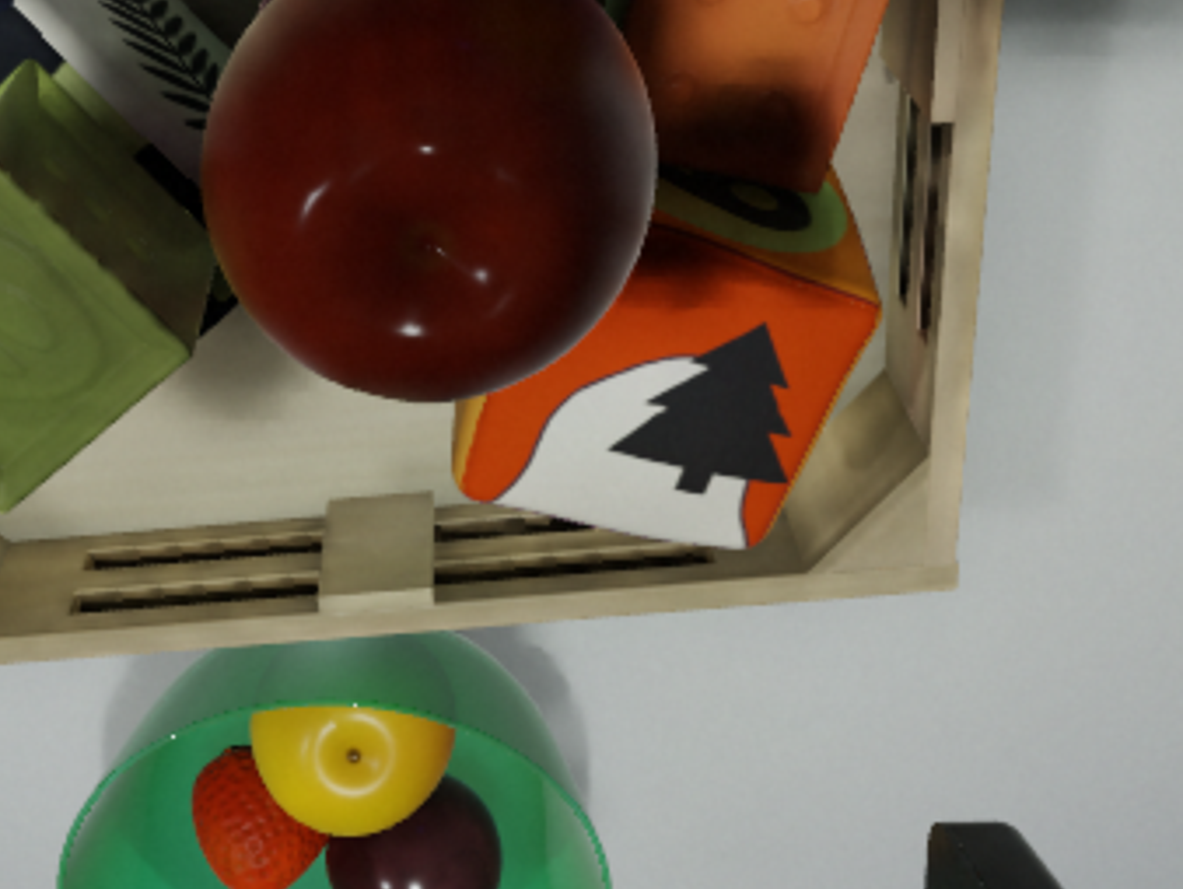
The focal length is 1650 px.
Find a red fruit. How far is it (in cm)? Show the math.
Position in the image: (418, 180)
Edges: (200, 166), (657, 166)
Span in the image = 657 - 200 = 457 px
Actual span ≈ 7.3 cm
Depth = focal length × actual span / span in the image = 1650 × 7.3 / 457 = 26.4 cm
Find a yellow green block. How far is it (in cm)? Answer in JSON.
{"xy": [5, 337], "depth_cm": 30.5}
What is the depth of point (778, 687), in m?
0.521
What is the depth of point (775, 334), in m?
0.352
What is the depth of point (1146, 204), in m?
0.435
